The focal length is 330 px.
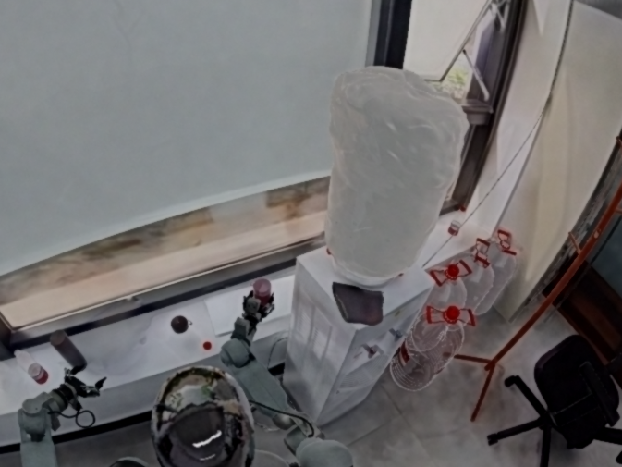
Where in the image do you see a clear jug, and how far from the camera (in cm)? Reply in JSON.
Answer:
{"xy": [432, 326], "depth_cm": 126.5}

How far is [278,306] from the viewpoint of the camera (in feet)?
4.292

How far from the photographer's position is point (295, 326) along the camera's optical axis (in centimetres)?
107.8

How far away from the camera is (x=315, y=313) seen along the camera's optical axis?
2.997 ft

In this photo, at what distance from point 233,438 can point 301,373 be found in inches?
36.23

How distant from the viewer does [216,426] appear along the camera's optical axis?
0.294m

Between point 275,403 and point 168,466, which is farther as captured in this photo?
point 275,403

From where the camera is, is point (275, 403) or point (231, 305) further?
point (231, 305)

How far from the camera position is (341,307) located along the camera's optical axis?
30.66 inches

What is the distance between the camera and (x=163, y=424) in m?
0.286

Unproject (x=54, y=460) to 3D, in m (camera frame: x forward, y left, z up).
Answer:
(0.487, 0.618, -0.566)

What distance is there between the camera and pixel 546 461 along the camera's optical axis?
1061mm

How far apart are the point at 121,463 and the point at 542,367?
154.0cm

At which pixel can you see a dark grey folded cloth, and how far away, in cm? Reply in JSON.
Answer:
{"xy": [354, 299], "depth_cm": 78.8}

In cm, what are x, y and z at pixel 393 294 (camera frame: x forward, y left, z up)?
(83.6, -21.8, -15.6)

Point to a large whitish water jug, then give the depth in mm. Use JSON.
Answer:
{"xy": [404, 127], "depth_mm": 512}

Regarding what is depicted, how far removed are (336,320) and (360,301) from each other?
0.287ft

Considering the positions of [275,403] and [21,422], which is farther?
[275,403]

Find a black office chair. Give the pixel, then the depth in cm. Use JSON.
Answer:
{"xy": [568, 392], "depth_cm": 99.1}

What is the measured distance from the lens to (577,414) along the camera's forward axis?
2.696 ft

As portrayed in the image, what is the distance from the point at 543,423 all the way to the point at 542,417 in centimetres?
3.2

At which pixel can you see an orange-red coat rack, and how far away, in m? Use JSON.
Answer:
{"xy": [571, 272], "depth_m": 0.988}
